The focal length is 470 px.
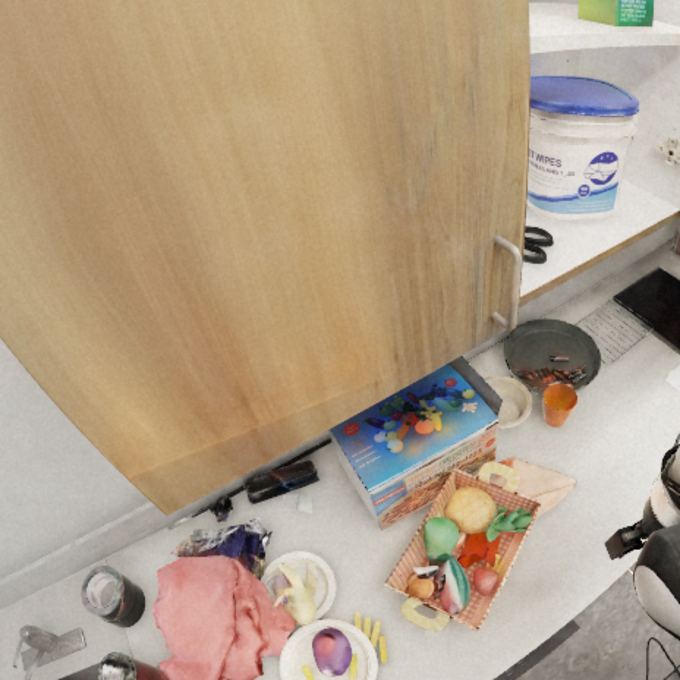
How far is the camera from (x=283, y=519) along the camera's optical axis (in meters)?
0.954

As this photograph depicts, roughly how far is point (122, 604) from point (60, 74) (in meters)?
0.928

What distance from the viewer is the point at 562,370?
3.502ft

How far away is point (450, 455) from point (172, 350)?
0.611 meters

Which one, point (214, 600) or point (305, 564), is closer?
point (214, 600)

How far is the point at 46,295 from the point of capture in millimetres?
267

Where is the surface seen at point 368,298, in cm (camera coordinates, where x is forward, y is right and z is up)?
(40.5, 2.4, 3.6)

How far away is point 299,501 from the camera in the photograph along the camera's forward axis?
0.973 metres

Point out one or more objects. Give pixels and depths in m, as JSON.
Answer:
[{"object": "dark gray round pan", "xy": [531, 350], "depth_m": 1.143}, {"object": "coral red cloth", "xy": [224, 601], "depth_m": 0.751}]

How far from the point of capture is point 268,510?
38.39 inches

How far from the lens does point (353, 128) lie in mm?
305

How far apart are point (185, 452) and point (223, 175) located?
246 mm

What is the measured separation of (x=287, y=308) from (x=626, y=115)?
0.537 meters

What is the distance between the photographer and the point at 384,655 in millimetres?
705

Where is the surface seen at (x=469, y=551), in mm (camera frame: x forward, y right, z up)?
(777, 231, -385)

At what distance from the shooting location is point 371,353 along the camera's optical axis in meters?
0.448

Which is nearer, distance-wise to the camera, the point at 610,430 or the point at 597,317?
the point at 610,430

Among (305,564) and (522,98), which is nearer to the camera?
(522,98)
